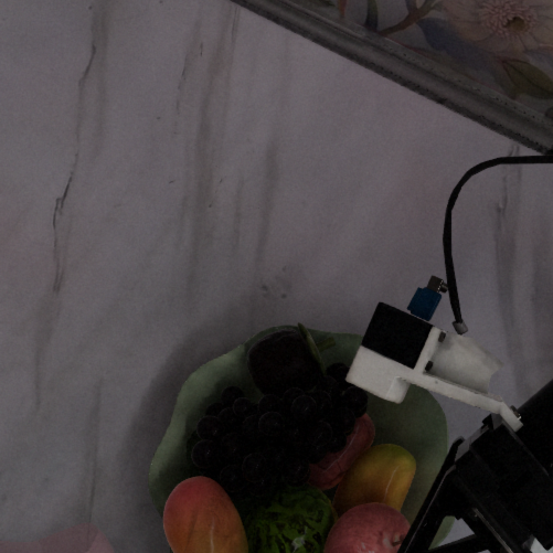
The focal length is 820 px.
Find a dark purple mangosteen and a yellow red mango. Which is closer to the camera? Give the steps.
Dark purple mangosteen: at (301, 369), depth ≈ 60.7 cm
Yellow red mango: at (204, 530), depth ≈ 54.2 cm
Depths: 54.2 < 60.7
Closer: yellow red mango
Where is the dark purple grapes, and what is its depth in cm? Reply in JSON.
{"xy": [219, 453], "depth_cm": 59.5}
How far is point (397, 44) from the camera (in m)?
0.92
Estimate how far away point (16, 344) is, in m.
0.69
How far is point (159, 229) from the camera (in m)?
0.75
